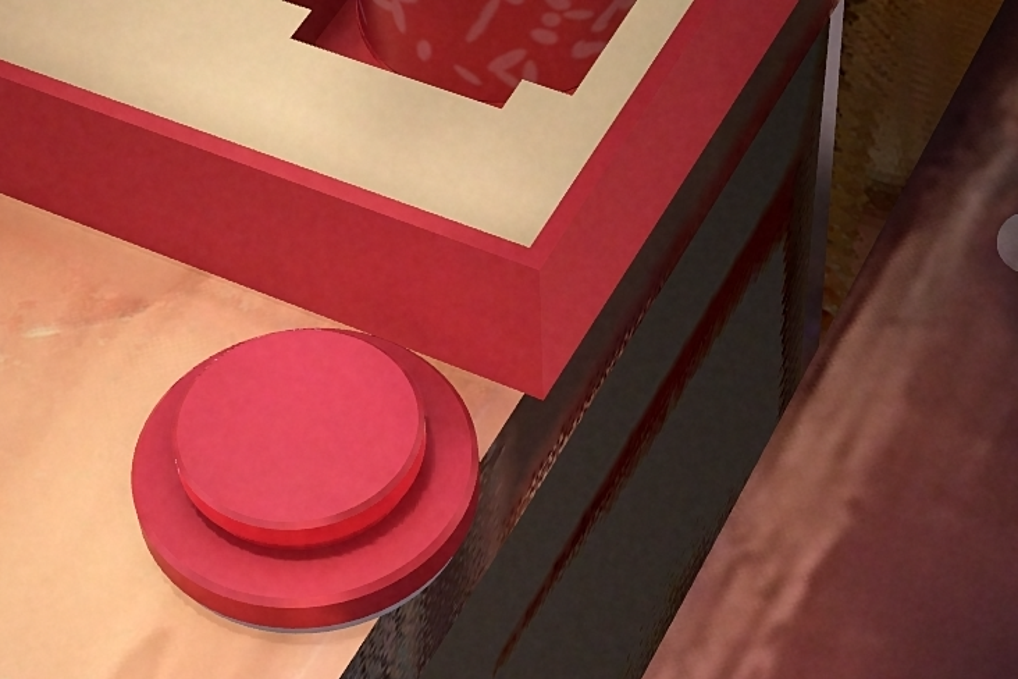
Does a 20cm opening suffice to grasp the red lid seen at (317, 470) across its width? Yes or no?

Yes.

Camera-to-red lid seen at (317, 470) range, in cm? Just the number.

64.9

